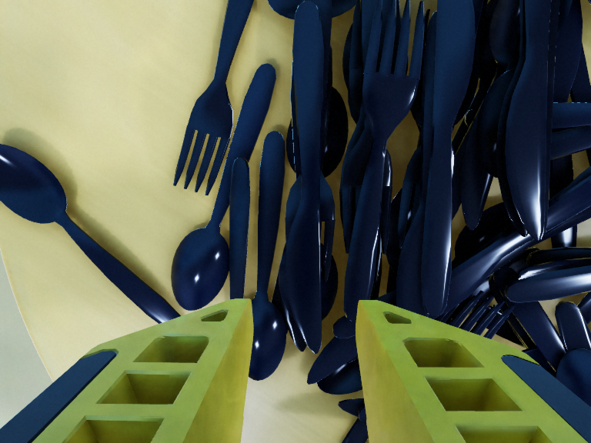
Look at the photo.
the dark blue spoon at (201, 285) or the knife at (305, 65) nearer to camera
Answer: the knife
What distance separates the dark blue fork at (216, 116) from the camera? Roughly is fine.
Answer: 19 centimetres
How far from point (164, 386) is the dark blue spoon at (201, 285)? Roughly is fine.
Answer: 14 centimetres
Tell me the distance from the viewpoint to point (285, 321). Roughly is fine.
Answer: 20 centimetres
